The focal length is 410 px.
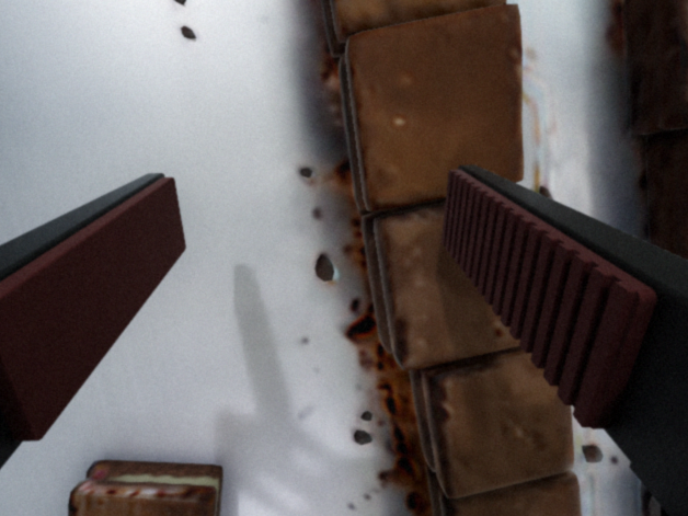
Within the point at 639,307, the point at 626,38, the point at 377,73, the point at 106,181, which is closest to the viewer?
the point at 639,307

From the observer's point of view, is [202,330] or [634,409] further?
[202,330]

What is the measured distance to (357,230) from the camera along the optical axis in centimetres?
17.2

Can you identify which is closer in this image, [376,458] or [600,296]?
[600,296]

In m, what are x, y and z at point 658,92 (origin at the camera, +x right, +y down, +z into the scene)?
(0.120, -0.064, 0.165)

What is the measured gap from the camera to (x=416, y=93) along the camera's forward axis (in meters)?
0.135

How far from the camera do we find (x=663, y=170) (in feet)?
0.579

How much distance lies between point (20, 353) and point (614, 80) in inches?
8.54

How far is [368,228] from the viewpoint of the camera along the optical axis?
16.0cm

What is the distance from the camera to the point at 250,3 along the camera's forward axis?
5.96 inches

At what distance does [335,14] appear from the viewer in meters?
0.135

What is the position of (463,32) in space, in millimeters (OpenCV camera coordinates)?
(38, -73, 134)

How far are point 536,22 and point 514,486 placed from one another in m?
0.190

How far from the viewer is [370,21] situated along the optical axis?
0.135 m

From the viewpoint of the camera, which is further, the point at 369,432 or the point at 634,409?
the point at 369,432

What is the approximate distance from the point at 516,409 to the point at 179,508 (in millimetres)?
139

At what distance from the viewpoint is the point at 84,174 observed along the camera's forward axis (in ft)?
0.500

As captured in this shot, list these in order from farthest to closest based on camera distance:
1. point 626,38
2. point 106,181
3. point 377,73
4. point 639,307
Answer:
point 626,38 → point 106,181 → point 377,73 → point 639,307

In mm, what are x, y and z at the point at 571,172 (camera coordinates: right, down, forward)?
(97, -37, 181)

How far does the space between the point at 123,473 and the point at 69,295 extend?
0.146m

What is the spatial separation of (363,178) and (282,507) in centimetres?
15.7

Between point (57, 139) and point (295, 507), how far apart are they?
7.47 inches

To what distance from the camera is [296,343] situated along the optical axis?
176 millimetres
